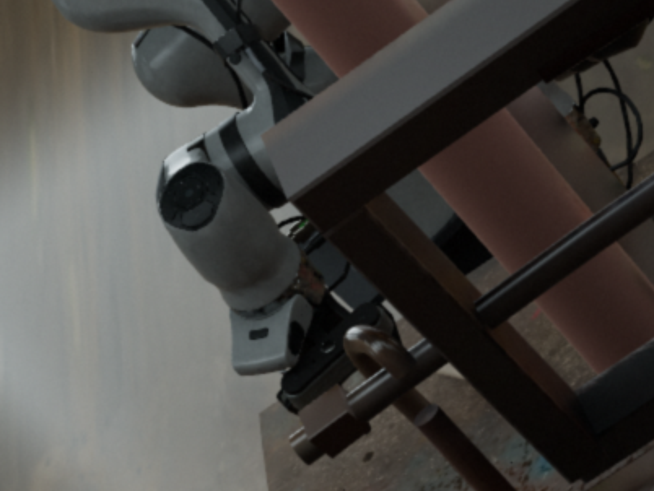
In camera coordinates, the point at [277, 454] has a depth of 3.37 meters.
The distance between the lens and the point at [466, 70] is 1.98 meters.
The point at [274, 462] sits 3.36 meters from the camera.
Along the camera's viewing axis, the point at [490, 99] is 1.99 meters out.
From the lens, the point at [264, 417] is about 3.44 meters away.
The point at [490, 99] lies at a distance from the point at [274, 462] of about 1.41 meters.
